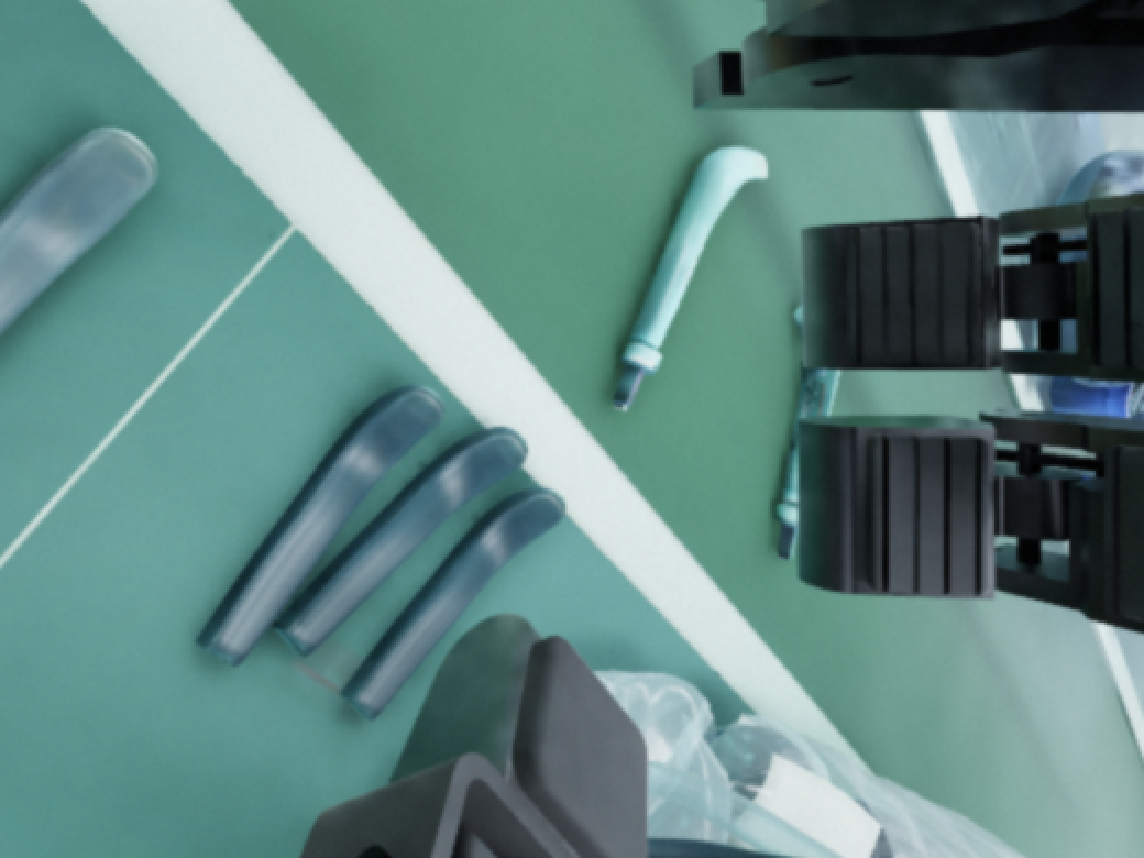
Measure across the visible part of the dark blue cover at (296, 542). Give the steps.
Actual size: about 12.6 cm
Edge pixels: (208, 650), (423, 387)
Size in the image = sqrt((423 - 208)^2 + (650 - 387)^2) = 340 px
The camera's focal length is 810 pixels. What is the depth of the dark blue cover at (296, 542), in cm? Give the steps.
Depth = focal length * actual size / size in the image = 810 * 12.6 / 340 = 30.0 cm
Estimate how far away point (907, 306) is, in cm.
12.0
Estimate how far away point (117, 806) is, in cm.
29.2
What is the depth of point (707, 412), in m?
0.51
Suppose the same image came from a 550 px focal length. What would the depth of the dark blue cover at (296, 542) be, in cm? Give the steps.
Depth = focal length * actual size / size in the image = 550 * 12.6 / 340 = 20.4 cm
